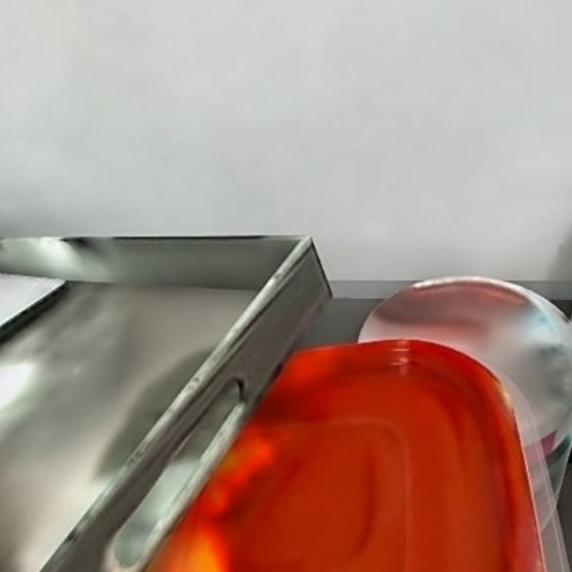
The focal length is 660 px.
The range from the camera to the point at (300,73) is 357 mm.
The range from the camera to the point at (404,113) is 363 mm.
The range from the camera to the point at (226,84) is 368 mm.
The range from the camera to the point at (420,112) is 362 mm.
The range from the camera to the point at (118,219) is 448 mm.
The range from the camera to the point at (285,241) is 289 mm.
The z-distance from the camera to the point at (208,303) is 327 mm.
distance from the point at (300,73) to the point at (118,219) is roughly 167 mm
